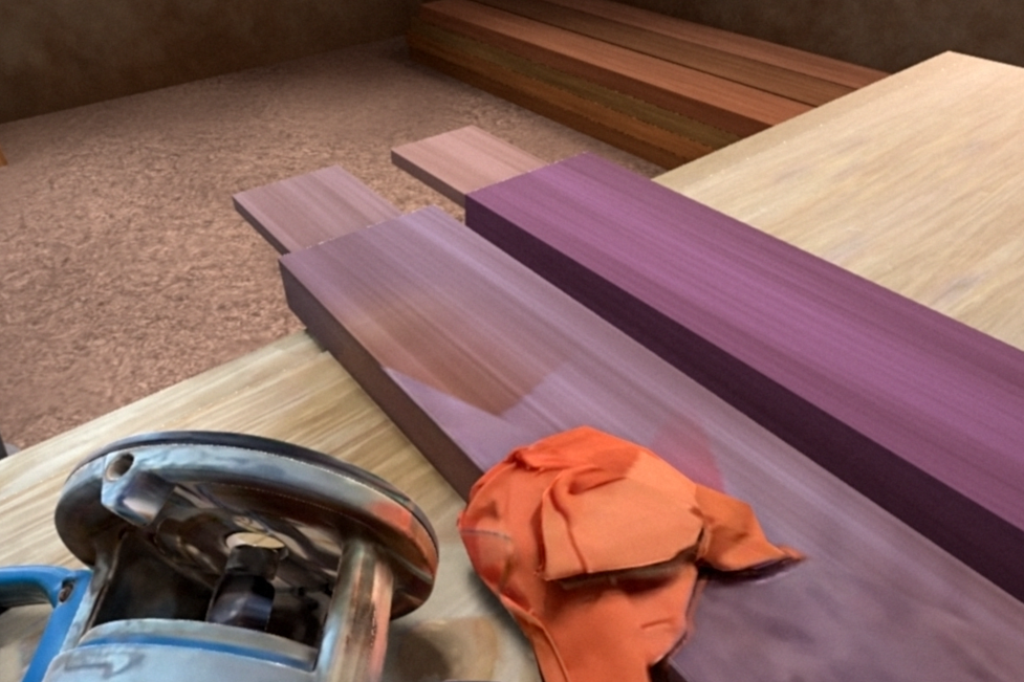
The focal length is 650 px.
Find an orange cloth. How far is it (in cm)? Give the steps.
Location: (564, 562)
Edge pixels: (456, 521), (676, 644)
Apparent span = √((676 − 456)² + (644 − 521)²) = 252 px
Actual span ≈ 10.4 cm
Depth = focal length × actual span ÷ apparent span = 650 × 10.4 ÷ 252 = 26.8 cm
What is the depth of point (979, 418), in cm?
34.2
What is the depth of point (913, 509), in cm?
33.0
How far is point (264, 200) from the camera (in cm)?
55.4
